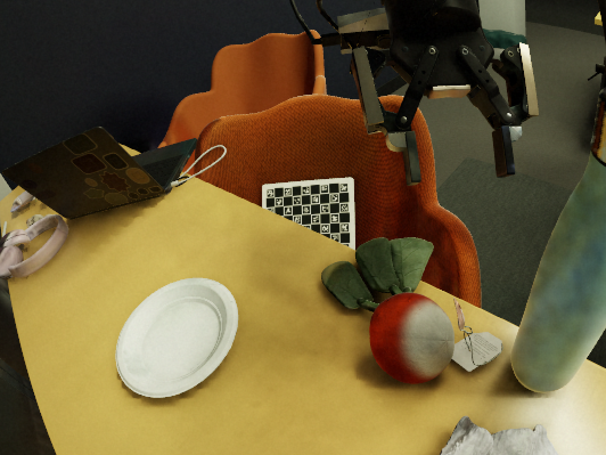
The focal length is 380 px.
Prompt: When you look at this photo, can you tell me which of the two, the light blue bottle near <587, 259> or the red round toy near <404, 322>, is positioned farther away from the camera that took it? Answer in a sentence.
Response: For the light blue bottle near <587, 259> versus the red round toy near <404, 322>, the deeper object is the red round toy.

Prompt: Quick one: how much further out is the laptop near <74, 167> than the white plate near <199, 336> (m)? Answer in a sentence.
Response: Measured from the camera, the laptop near <74, 167> sits behind the white plate near <199, 336> by 0.178m.

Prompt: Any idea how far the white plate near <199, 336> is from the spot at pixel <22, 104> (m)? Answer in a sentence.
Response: Going straight from the white plate near <199, 336> to the spot at pixel <22, 104> covers 1.277m.

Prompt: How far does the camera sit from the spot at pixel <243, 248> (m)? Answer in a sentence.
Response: The camera sees the spot at pixel <243, 248> at a depth of 0.535m.

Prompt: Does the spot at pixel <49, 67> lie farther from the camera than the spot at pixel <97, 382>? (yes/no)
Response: yes

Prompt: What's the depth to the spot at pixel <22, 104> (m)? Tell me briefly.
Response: The spot at pixel <22, 104> is at a depth of 1.100m.

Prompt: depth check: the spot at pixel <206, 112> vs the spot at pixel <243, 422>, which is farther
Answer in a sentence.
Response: Of the spot at pixel <206, 112> and the spot at pixel <243, 422>, the one farther from the camera is the spot at pixel <206, 112>.

